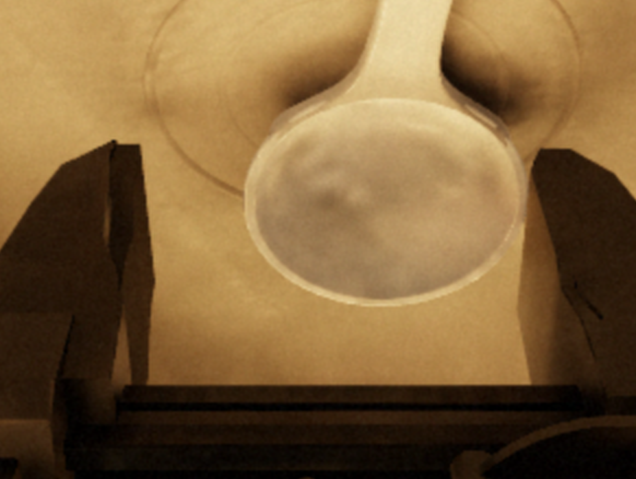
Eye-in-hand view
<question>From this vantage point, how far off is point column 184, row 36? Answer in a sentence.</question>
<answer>That's 164 mm.</answer>
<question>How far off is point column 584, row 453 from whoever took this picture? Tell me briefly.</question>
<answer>124 mm.</answer>
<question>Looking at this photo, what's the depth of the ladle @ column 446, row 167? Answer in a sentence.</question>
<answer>I'd estimate 182 mm.</answer>
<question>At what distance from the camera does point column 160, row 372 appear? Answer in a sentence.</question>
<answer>The depth is 240 mm.</answer>
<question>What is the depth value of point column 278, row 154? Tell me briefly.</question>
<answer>Roughly 174 mm.</answer>
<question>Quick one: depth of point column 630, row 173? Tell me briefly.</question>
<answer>Looks like 191 mm.</answer>
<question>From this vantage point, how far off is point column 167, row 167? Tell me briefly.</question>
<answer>Roughly 188 mm from the viewpoint.</answer>
